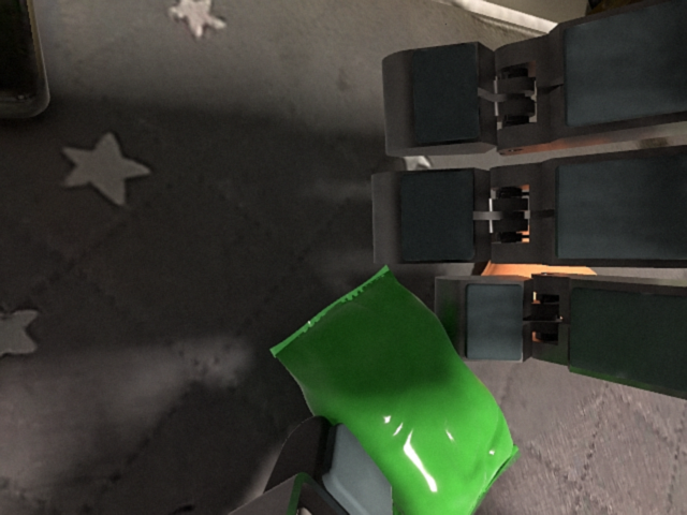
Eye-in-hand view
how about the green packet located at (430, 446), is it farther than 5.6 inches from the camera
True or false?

False.

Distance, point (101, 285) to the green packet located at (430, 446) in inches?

Approximately 4.3 inches.

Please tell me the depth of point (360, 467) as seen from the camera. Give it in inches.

Approximately 3.9 inches.

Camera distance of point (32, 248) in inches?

Approximately 5.2 inches.

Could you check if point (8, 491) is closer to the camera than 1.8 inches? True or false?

False.

